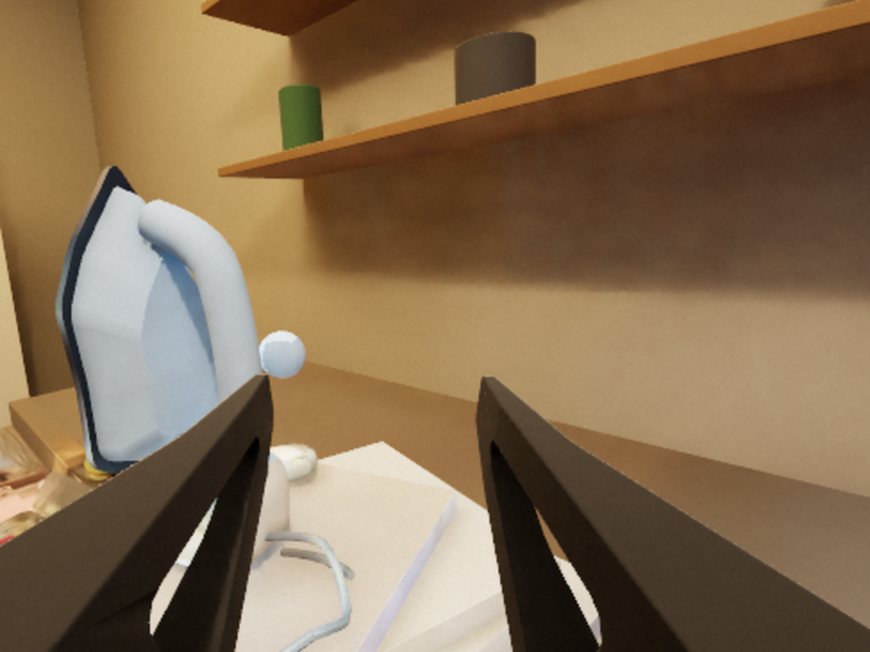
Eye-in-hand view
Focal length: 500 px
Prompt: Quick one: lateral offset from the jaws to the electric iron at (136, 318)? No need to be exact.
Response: 0.15 metres left or so.

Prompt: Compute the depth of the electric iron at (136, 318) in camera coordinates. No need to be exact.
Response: Depth: 0.32 metres.

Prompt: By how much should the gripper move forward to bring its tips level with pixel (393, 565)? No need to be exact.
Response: Roughly 0.10 metres.

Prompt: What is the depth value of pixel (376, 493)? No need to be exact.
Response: Maybe 0.42 metres.

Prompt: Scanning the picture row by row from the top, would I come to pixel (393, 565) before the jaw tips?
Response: No.

